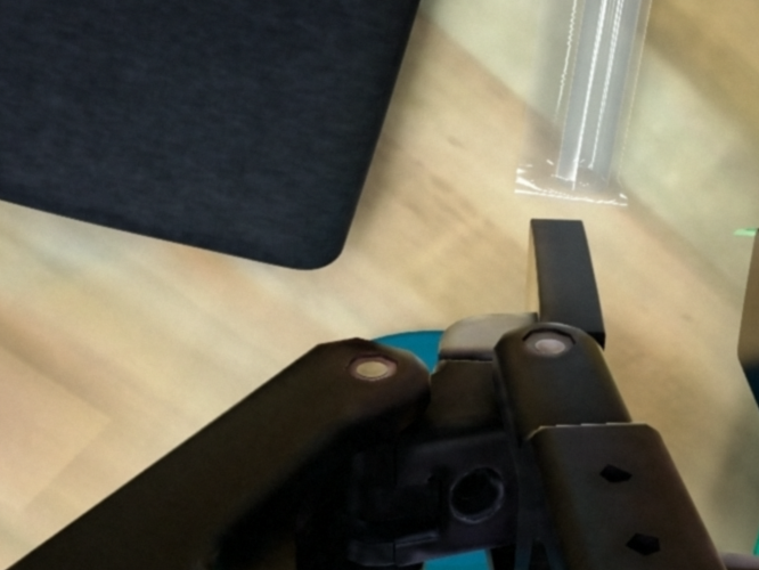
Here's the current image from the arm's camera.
[request] how far ahead of the gripper tips is the point at (x=58, y=459) along its axis
[reply] 10.2 centimeters.
[request] by how far is the point at (x=58, y=459) above or below the gripper axis in the wrist cam image
[reply] 9.4 centimeters down.
[request] Can you confirm the point at (x=58, y=459) lies to the right of the end effector? (Y/N)
[reply] N.
